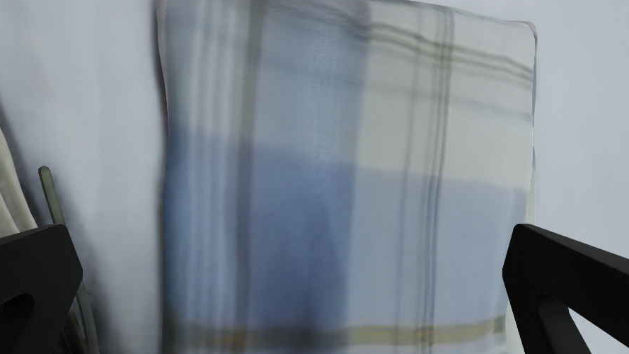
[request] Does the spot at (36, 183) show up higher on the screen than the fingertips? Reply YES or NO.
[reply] YES.
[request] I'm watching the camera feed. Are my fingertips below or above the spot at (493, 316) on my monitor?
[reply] In the picture, the fingertips are above the spot at (493, 316).
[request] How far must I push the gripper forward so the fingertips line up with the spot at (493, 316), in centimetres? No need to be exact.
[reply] 8 cm forward.
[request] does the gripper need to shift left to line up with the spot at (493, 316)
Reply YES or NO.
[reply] NO
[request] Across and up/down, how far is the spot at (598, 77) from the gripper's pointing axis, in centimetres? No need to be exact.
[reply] You'd move 20 cm right and 2 cm down.
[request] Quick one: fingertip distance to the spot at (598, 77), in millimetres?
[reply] The spot at (598, 77) is 298 mm away.
